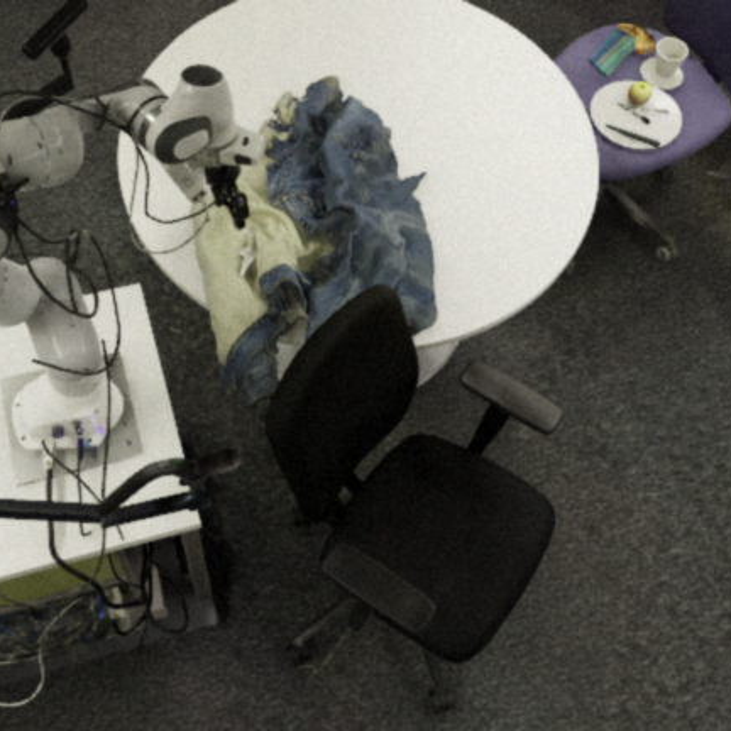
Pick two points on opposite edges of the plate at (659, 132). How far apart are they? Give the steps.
Actual size ≈ 26.1 cm
Edges: (590, 115), (681, 115)
Apparent size = 681 - 590 = 91 px
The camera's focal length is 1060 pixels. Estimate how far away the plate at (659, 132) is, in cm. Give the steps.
Distance = focal length × actual size / apparent size = 1060 × 26.1 / 91 = 304.0 cm
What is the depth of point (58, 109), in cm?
170.7
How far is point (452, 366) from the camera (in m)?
3.192
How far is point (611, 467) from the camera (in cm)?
304.9
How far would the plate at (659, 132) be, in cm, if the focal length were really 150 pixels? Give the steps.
Distance = focal length × actual size / apparent size = 150 × 26.1 / 91 = 43.0 cm
